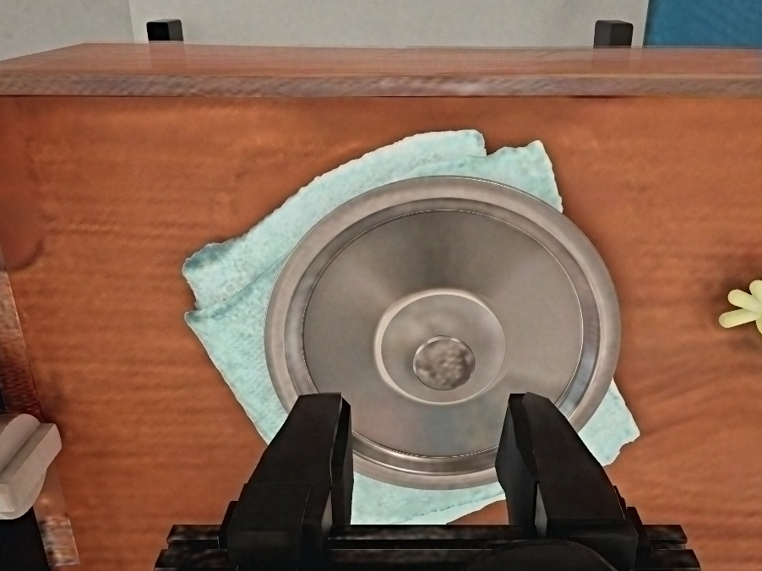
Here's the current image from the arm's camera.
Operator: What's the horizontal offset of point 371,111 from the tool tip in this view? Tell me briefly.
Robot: 1.5 cm left, roughly.
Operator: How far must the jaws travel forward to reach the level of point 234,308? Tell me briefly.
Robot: 3.0 cm along the approach axis.
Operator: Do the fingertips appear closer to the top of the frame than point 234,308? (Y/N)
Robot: N.
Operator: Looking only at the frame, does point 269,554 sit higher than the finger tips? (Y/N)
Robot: N.
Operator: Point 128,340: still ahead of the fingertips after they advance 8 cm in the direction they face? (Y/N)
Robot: N
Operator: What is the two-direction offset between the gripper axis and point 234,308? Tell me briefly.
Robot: Shift 5.4 cm left and 1.9 cm up.
